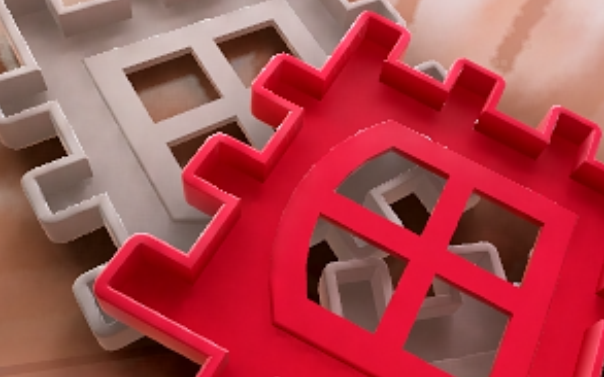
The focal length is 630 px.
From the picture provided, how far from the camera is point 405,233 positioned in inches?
2.81

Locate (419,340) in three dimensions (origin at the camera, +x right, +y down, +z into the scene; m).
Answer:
(0.014, 0.018, 0.073)

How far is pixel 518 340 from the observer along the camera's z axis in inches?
2.61

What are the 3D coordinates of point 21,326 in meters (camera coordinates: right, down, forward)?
(-0.029, 0.014, 0.072)

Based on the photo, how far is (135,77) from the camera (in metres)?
0.089

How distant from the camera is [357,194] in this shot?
8.1 centimetres

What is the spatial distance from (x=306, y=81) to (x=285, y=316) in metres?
0.029

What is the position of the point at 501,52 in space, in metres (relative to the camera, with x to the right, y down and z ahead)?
(0.033, -0.022, 0.099)

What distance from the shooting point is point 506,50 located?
0.325 feet

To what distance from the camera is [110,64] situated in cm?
8.6

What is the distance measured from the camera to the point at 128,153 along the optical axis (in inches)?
3.19

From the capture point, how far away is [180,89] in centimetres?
8.9

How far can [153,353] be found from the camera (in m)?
0.072
